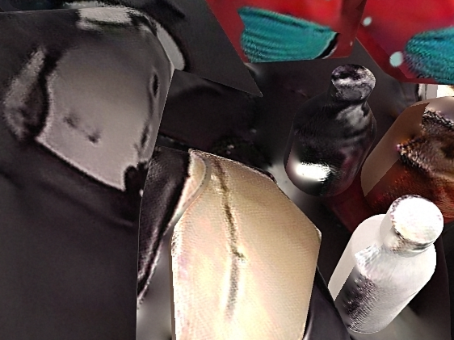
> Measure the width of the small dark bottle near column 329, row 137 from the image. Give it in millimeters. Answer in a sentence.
It's about 52 mm across.
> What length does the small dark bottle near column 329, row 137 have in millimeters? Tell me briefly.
Probably 92 mm.
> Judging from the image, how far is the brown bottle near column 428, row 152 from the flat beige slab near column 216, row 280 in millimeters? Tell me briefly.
roughly 142 mm
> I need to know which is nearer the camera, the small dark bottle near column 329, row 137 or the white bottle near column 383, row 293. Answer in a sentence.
The white bottle is nearer.
